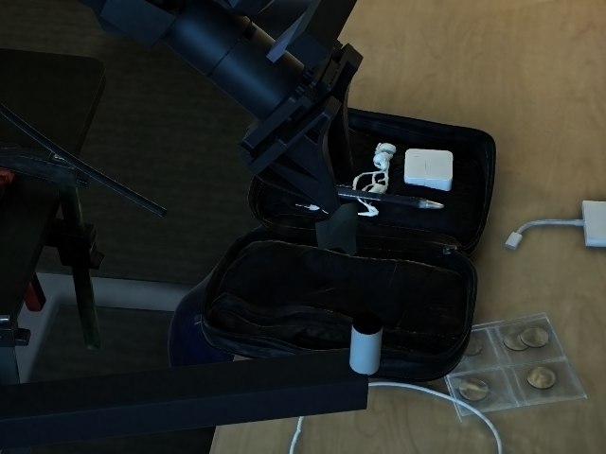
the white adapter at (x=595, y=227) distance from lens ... 1.37 m
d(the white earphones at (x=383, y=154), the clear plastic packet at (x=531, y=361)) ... 0.27 m
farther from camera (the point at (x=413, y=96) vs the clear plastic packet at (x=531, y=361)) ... The point at (x=413, y=96)
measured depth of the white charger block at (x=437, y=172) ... 1.39 m
